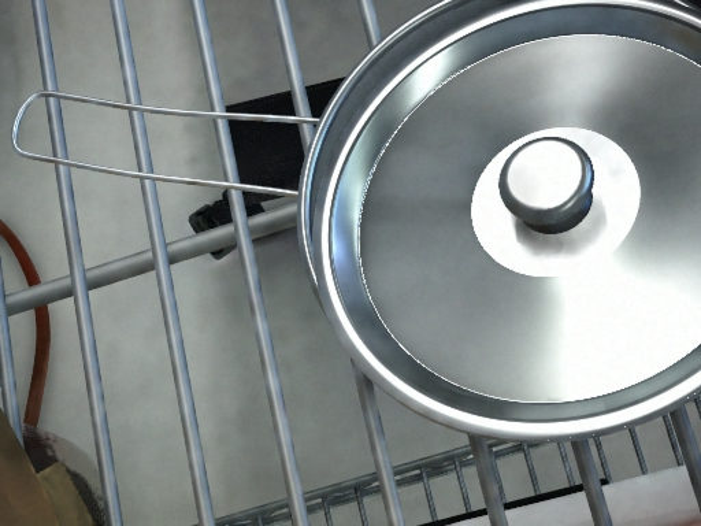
From this vantage point, how far off is the silver pot at <392, 47>?
14.2 inches, roughly.
From this vantage point, how far off is the point at <211, 92>?
The depth is 15.9 inches.
Measure how much further back the point at <136, 143> is relative to the point at <559, 196>.
By about 3.3 inches.
